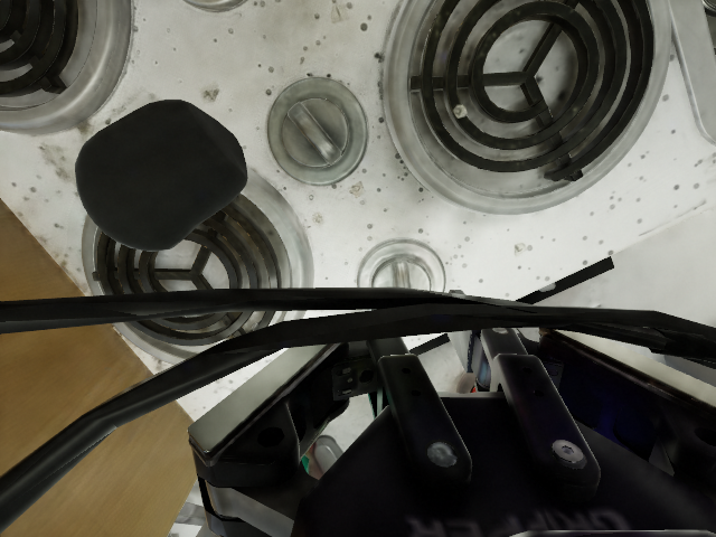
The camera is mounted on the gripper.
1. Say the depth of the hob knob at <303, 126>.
approx. 6.6 in
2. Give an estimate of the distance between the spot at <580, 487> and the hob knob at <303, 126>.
approx. 6.4 in
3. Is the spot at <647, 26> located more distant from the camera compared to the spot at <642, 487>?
yep
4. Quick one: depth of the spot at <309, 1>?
approx. 6.6 in
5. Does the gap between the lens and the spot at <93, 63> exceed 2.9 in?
yep
